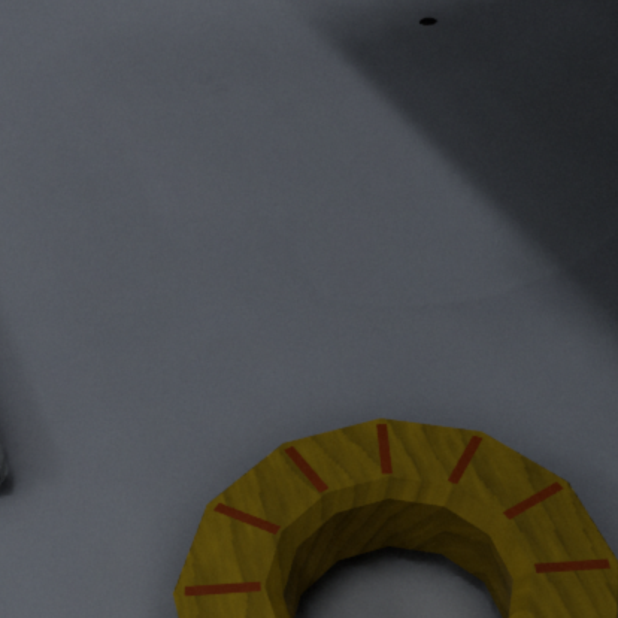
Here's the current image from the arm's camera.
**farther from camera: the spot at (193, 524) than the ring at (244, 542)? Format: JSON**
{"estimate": true}

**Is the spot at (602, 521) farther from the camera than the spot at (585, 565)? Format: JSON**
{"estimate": true}

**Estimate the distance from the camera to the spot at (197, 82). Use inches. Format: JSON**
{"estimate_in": 10.0}

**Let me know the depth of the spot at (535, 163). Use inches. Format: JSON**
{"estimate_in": 8.9}

